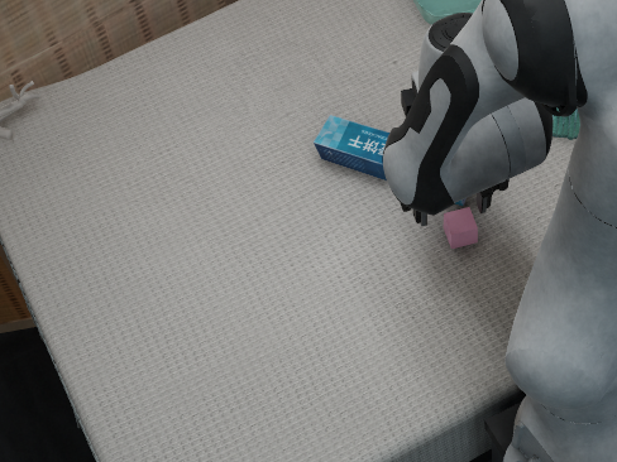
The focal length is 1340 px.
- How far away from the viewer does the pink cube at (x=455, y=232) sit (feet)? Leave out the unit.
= 5.5
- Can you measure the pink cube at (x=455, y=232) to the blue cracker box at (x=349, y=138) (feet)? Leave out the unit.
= 0.7
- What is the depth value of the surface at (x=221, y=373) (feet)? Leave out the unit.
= 5.4
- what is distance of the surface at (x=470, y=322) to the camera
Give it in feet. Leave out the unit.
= 5.4
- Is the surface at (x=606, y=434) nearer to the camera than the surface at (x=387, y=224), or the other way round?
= surface at (x=606, y=434)
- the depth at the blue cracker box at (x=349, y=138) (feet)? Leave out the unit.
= 5.8
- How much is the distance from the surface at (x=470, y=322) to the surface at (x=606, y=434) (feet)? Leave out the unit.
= 0.9
